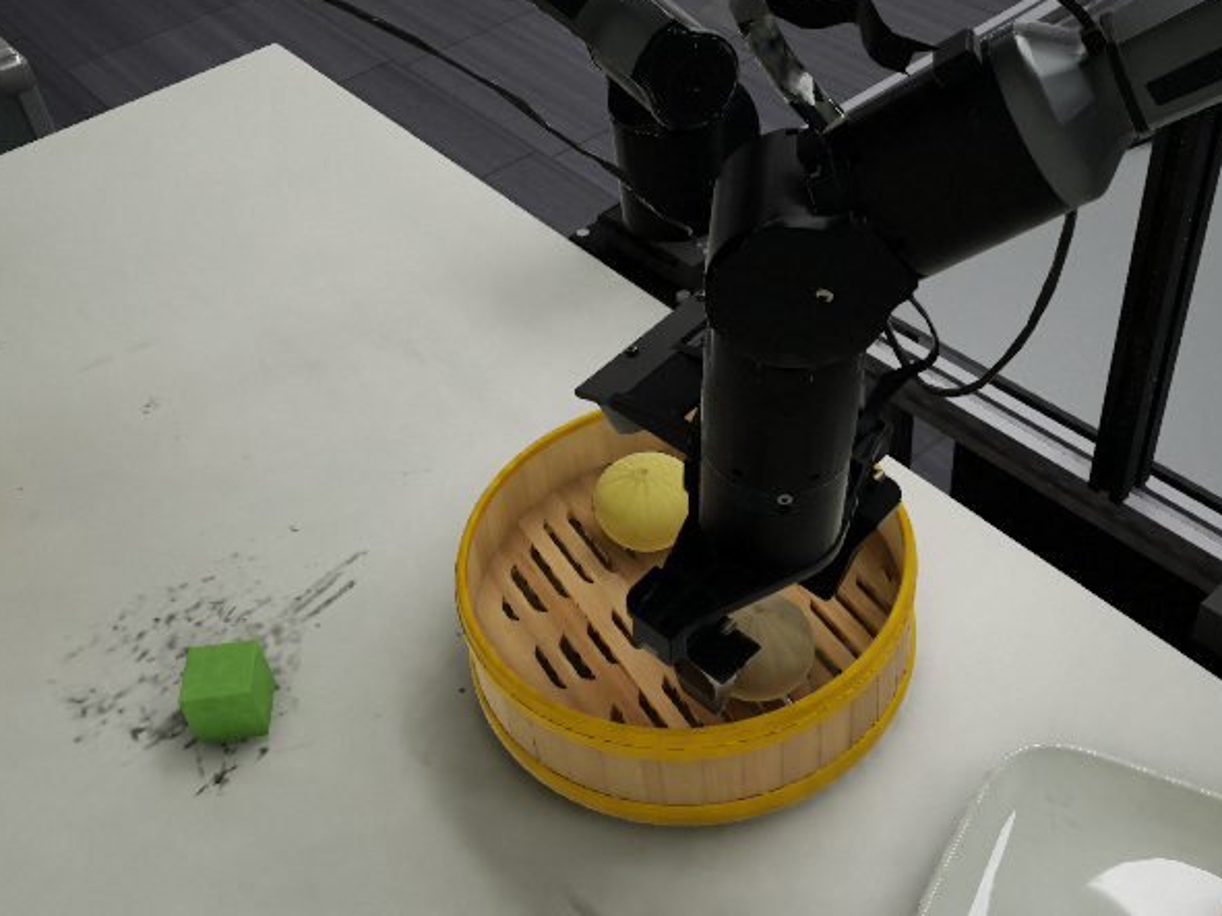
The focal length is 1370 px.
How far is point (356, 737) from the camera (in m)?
0.655
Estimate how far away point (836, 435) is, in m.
0.482
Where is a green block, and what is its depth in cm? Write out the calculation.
Location: (228, 675)
Edges: (220, 643), (232, 740)
Size in the image = √((232 − 220)² + (740 − 643)²) = 98 px
Real size ≈ 4.7 cm
Depth = focal length × real size / size in the image = 1370 × 4.7 / 98 = 65.7 cm
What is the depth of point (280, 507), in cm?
77.4
